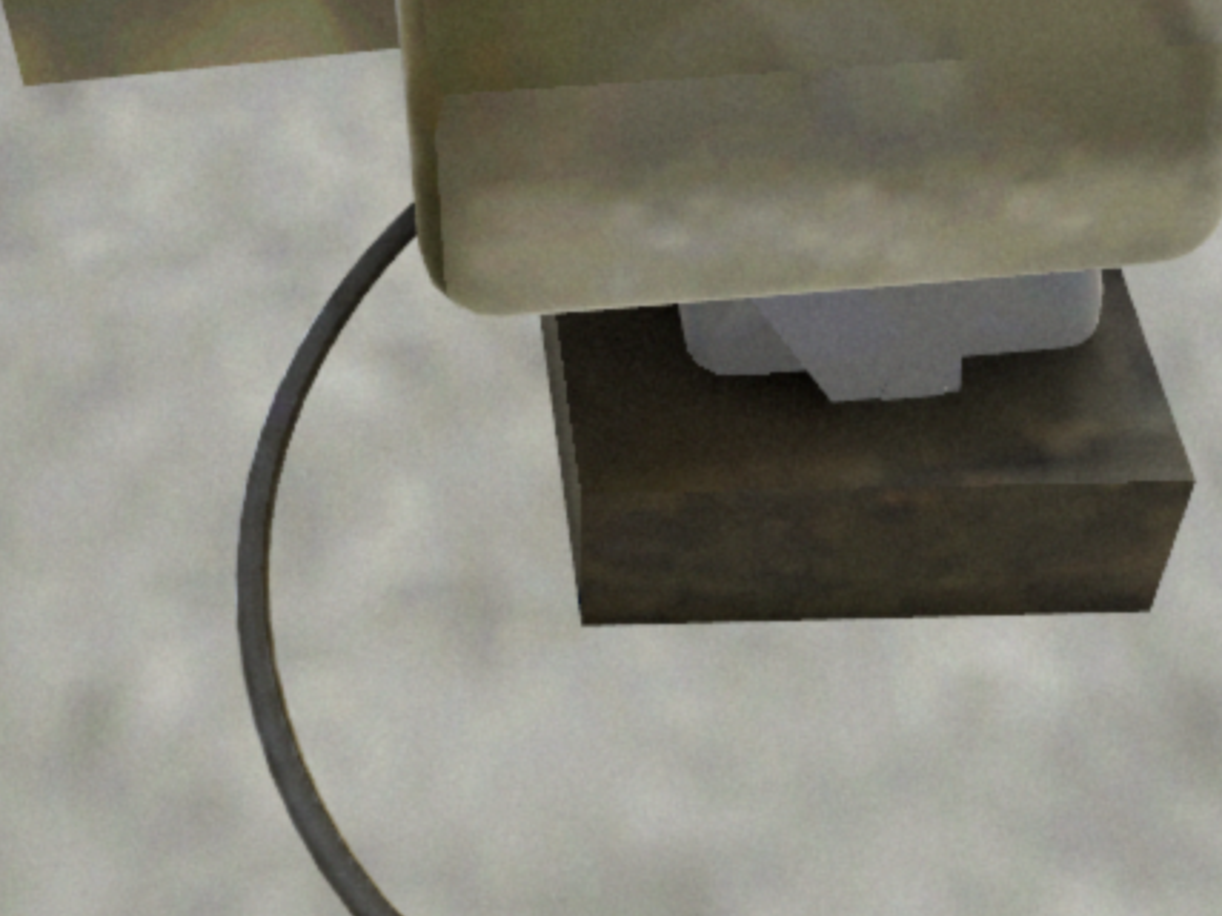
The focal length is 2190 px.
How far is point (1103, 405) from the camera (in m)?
0.243
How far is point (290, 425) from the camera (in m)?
0.263
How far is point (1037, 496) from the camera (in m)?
0.238
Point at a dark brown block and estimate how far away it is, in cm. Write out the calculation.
Pixel: (685, 447)
Endpoints: (563, 485), (1178, 435)
Span in pixels = √((1178 - 563)² + (485 - 435)²) = 617 px
Actual span ≈ 6.8 cm
Depth = focal length · actual span / span in pixels = 2190 · 6.8 / 617 = 24.1 cm
